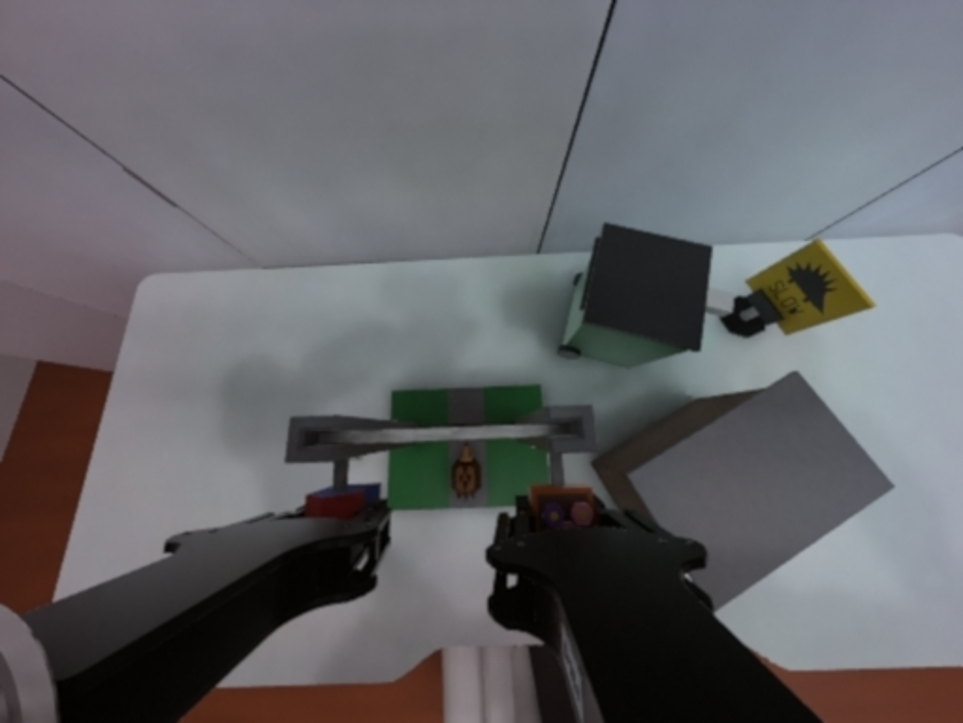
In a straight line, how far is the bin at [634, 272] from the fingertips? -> 0.223 meters.
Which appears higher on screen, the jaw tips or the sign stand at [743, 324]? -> The sign stand at [743, 324].
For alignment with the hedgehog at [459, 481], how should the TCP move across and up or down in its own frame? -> Left 0.074 meters, then down 0.019 meters.
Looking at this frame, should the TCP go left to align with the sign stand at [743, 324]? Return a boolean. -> False
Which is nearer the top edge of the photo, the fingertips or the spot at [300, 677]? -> The fingertips.
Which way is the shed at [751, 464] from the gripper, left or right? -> Right.
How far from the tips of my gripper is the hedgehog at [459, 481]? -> 0.143 meters.
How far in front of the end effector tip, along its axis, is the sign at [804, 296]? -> 0.109 meters.
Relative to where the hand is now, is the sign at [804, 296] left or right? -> Right.
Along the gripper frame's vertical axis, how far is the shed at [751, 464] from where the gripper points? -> Up 0.019 meters.
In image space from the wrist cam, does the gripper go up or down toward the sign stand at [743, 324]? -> Up.
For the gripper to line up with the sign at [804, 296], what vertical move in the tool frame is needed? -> Up 0.178 meters.
